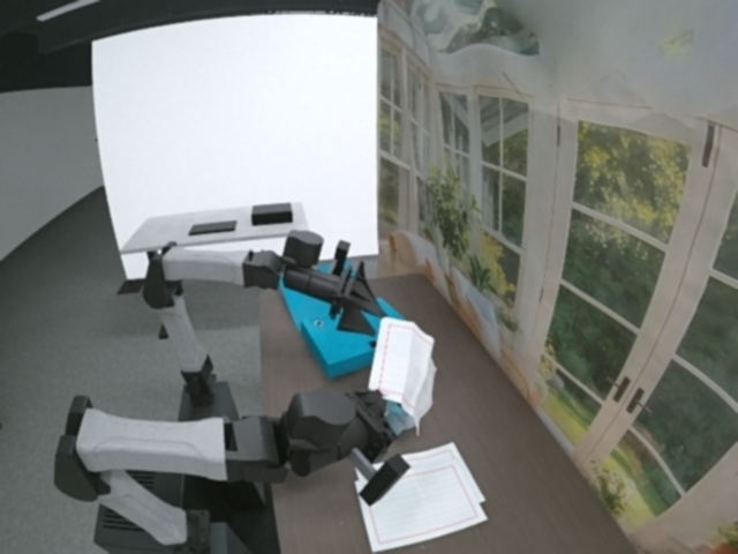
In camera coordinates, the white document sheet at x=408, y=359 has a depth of 0.625 m.
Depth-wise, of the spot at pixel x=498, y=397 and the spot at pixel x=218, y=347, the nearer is the spot at pixel x=498, y=397.
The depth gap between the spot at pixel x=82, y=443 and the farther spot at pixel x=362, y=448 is 0.185 m.
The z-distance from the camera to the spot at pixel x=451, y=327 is 1.218 m.
